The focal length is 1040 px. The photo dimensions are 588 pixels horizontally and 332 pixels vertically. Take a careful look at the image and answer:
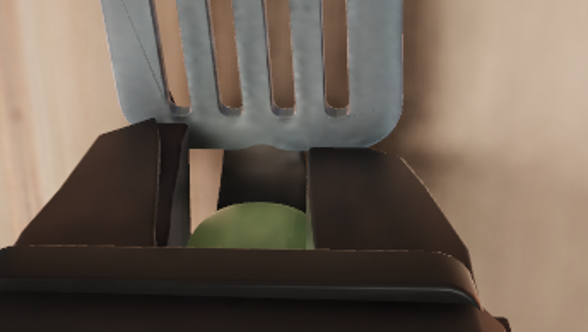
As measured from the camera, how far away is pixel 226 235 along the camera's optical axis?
116 mm

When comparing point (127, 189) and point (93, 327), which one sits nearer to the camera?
point (93, 327)

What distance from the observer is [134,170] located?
0.356 feet

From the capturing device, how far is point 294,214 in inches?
4.72

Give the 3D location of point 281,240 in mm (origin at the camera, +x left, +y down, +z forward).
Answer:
(1, 8, 115)

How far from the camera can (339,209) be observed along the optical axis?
106 millimetres

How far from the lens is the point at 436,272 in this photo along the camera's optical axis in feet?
0.177

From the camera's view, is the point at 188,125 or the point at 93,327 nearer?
the point at 93,327

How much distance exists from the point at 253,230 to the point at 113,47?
0.084ft

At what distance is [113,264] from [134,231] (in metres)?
0.043

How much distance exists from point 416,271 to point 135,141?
6.5 centimetres

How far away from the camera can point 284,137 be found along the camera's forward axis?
0.400 ft

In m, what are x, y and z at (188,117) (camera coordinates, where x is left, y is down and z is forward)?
(0.012, -0.006, 0.121)

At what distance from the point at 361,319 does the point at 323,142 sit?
0.071 metres

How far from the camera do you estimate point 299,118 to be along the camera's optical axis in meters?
0.120

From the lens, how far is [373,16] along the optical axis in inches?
4.32

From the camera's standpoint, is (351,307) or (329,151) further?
(329,151)

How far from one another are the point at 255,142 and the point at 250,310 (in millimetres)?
71

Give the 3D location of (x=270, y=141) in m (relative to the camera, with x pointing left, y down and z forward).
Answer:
(0.003, -0.003, 0.122)

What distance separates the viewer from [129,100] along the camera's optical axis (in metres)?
0.120

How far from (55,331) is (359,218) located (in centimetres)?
5.7
